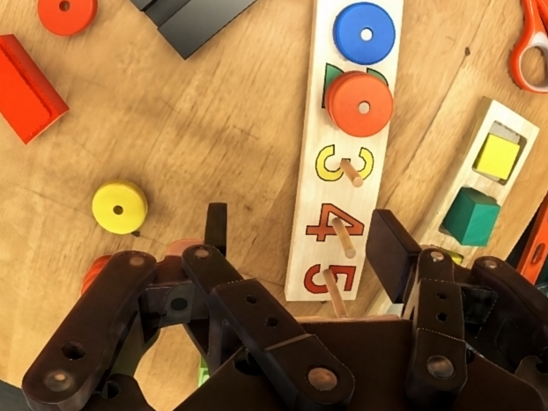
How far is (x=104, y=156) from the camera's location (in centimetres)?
25.9

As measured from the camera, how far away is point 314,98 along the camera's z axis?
246 millimetres

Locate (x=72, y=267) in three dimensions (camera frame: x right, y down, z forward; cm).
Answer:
(-14.9, 4.8, 29.1)

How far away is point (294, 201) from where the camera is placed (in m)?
0.29

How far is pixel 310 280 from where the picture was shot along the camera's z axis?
0.30m

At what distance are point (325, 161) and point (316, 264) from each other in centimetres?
7.6

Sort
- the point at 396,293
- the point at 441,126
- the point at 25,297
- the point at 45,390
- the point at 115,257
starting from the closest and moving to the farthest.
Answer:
the point at 45,390 → the point at 115,257 → the point at 396,293 → the point at 441,126 → the point at 25,297

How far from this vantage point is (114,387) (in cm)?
8.1

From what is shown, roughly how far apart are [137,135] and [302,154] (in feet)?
0.34

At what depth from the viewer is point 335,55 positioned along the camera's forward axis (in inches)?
9.32

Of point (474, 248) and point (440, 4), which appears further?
point (474, 248)

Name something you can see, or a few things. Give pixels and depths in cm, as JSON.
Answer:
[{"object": "red brick", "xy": [0, 69], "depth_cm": 20.2}, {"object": "orange scissors", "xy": [536, 33], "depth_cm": 24.4}, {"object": "blue token", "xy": [371, 51], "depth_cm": 22.8}, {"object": "red token", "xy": [70, 24], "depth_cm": 21.1}, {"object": "orange token", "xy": [350, 115], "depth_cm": 23.2}, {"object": "green block", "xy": [460, 218], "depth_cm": 28.1}]

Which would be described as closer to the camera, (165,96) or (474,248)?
(165,96)

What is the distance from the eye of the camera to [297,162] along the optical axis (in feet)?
0.91

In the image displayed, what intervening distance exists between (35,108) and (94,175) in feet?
0.21

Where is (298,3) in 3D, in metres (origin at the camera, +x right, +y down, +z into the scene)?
(0.017, -0.119, 0.233)

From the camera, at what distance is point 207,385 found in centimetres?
7.7

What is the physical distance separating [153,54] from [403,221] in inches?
8.18
